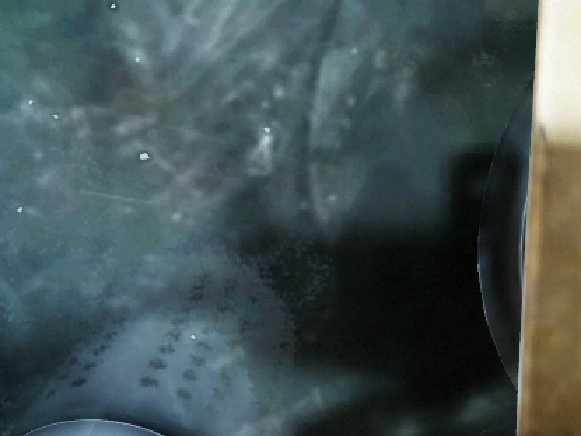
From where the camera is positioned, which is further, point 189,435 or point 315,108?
point 189,435

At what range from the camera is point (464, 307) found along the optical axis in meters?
0.340

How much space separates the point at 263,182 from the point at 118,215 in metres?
0.057

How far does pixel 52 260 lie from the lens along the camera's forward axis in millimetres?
353

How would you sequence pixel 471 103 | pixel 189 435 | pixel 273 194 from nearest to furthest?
1. pixel 471 103
2. pixel 273 194
3. pixel 189 435

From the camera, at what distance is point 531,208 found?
0.421 ft

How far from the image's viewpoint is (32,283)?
1.174ft

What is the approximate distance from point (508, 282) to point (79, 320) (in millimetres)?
168

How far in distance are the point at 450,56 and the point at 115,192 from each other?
13.2 centimetres

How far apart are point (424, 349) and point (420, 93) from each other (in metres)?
0.101

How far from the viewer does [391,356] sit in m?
0.350

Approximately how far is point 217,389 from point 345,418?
0.053m

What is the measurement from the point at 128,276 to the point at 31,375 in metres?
0.062

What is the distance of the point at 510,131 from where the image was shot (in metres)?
0.313

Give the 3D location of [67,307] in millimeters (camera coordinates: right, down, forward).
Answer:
(-86, 35, 359)

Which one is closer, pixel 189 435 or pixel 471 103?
pixel 471 103

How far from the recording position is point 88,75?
0.327m

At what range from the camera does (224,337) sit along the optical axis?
1.168ft

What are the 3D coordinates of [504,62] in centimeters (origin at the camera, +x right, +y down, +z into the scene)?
(7.4, -5.4, 30.8)

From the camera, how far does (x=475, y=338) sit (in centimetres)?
34.3

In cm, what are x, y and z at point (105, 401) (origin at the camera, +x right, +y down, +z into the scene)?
(-7.5, 7.5, 37.2)

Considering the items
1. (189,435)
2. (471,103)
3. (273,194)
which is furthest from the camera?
(189,435)
